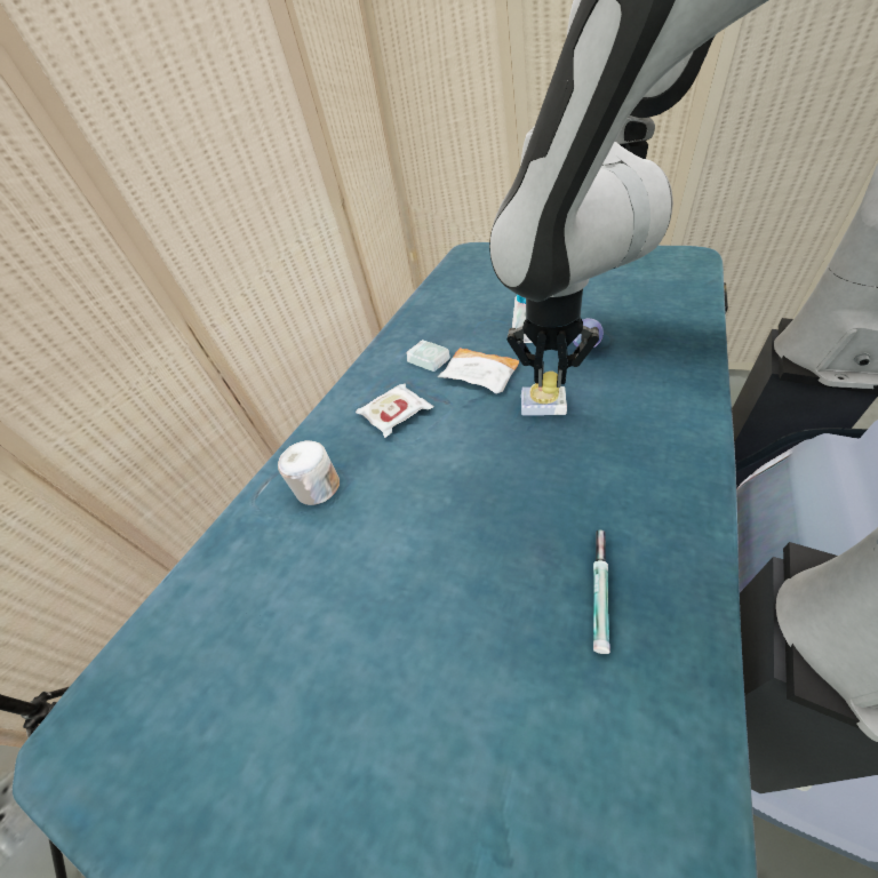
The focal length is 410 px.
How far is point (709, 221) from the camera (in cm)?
135.7
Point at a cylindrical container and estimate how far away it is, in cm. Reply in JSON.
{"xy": [326, 483], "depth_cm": 61.2}
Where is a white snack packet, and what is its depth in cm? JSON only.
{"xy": [400, 406], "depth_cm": 71.9}
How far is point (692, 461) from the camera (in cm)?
58.5
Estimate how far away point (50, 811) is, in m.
0.409
